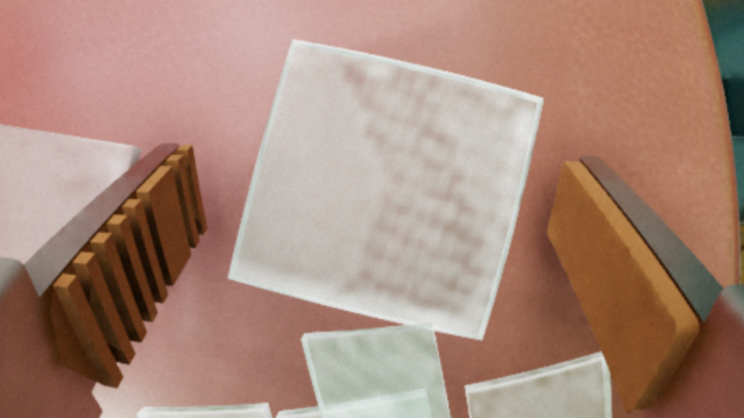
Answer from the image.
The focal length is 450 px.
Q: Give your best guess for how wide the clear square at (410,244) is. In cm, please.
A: approximately 5.0 cm
